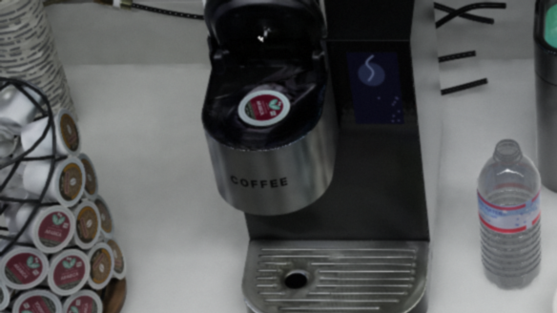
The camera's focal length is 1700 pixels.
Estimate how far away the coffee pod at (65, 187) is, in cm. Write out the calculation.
Physical size ≈ 5.1 cm
Edge pixels: (60, 204), (75, 157)
Size in pixels = √((75 − 60)² + (204 − 157)²) = 49 px
Distance from the camera = focal length × physical size / size in pixels = 1700 × 5.1 / 49 = 176.9 cm
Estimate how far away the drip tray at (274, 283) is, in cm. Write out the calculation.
Physical size ≈ 20.2 cm
Edge pixels: (242, 292), (429, 293)
Size in pixels = √((429 − 242)² + (293 − 292)²) = 187 px
Distance from the camera = focal length × physical size / size in pixels = 1700 × 20.2 / 187 = 183.6 cm
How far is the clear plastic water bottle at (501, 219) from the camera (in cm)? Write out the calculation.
Physical size ≈ 6.6 cm
Edge pixels: (478, 220), (540, 219)
Size in pixels = √((540 − 478)² + (220 − 219)²) = 62 px
Distance from the camera = focal length × physical size / size in pixels = 1700 × 6.6 / 62 = 181.0 cm
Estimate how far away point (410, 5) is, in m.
1.696
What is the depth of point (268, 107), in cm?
165.1
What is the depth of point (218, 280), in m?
1.901
